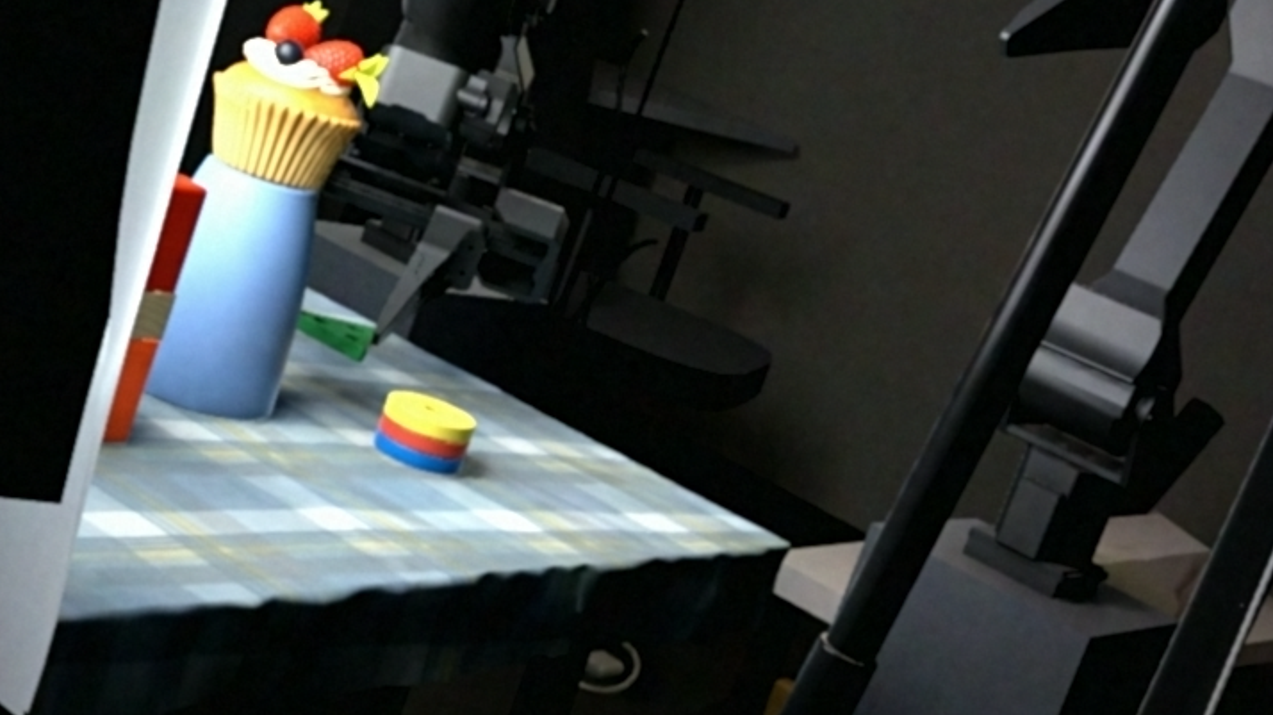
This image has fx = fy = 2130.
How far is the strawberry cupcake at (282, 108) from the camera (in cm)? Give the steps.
Physical size ≈ 6.9 cm
Opposite edges: (240, 171), (328, 43)
Size in the image = √((328 − 240)² + (171 − 43)²) = 155 px
Depth = focal length × physical size ÷ size in the image = 2130 × 6.9 ÷ 155 = 94.8 cm
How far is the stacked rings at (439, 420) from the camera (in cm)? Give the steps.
Physical size ≈ 4.3 cm
Opposite edges: (386, 402), (474, 432)
Size in the image = √((474 − 386)² + (432 − 402)²) = 93 px
Depth = focal length × physical size ÷ size in the image = 2130 × 4.3 ÷ 93 = 98.5 cm
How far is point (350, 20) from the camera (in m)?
2.13
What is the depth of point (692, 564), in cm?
100.3
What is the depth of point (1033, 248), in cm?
71.8
